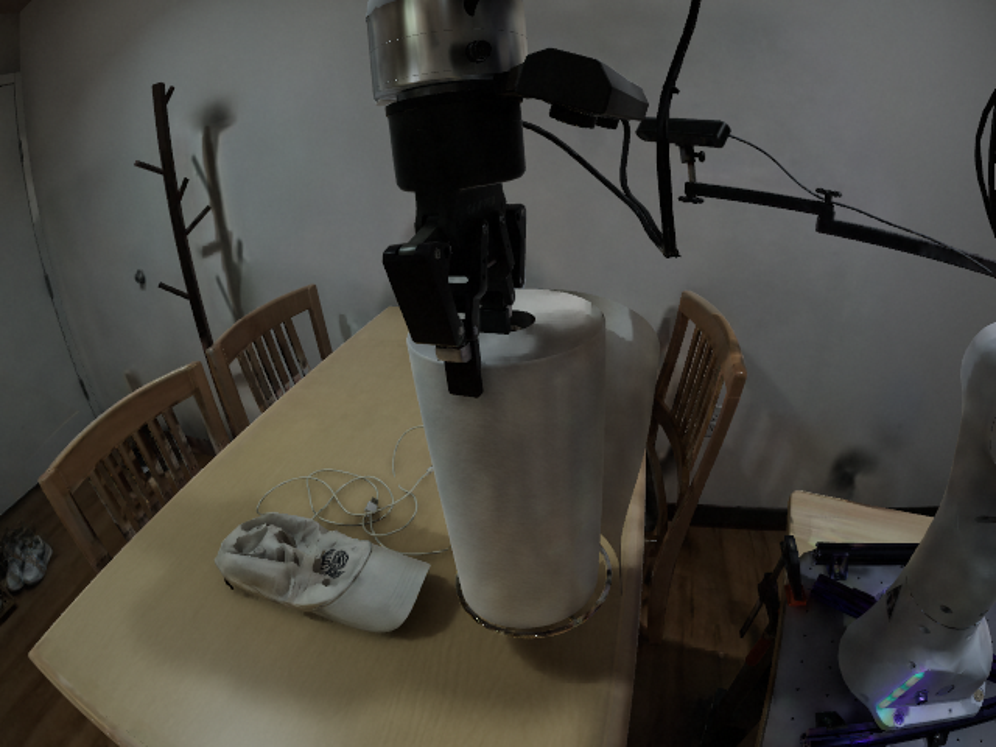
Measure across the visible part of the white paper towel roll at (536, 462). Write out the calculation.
Actual span ~ 16.3 cm
Edges: (437, 482), (647, 440)
Apparent span = sqrt((647 - 437)**2 + (482 - 440)**2) = 214 px
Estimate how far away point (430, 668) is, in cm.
45.9
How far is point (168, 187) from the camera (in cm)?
121.3
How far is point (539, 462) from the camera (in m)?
0.326
